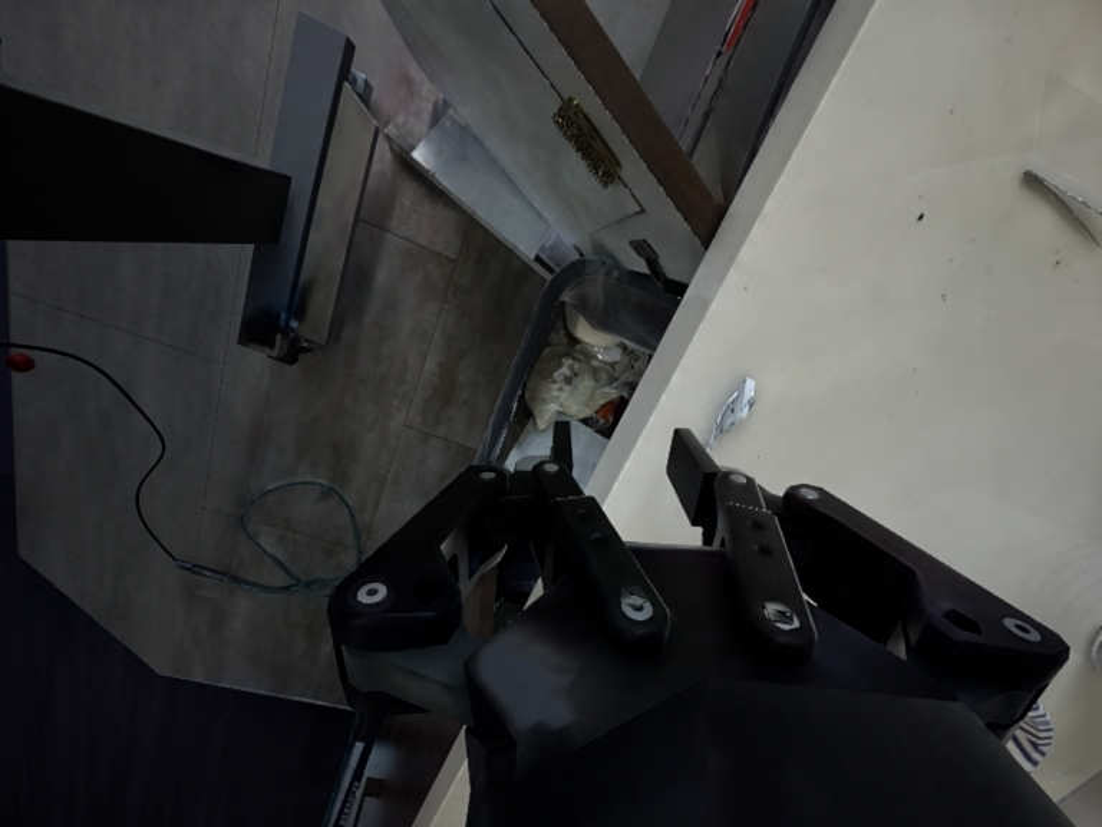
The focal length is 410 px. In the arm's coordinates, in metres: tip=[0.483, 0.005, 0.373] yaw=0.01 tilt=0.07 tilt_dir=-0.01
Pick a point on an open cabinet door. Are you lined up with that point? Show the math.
Open cabinet door: pixel (525, 101)
Going straight down, the gripper lands at: (554, 310)
Offset right in the image ≈ -0.044 m
Offset up in the image ≈ 0.170 m
Image right, in the arm's axes = (cos(yaw), sin(yaw)) = (cos(0.01), sin(0.01)) = (1.000, 0.010)
Image up, in the arm's axes = (-sin(yaw), cos(yaw)) = (-0.010, 1.000)
Move = offset right × image right + offset up × image up = -0.044 × (1.000, 0.010) + 0.170 × (-0.010, 1.000) = (-0.046, 0.170) m
Goal = tip + move = (0.483, 0.005) + (-0.046, 0.170) = (0.437, 0.175) m
Length of the move = √((-0.046)² + 0.170²) = 0.176 m
Lined up (within 0.02 m)? 0.176 ≥ 0.02, so no
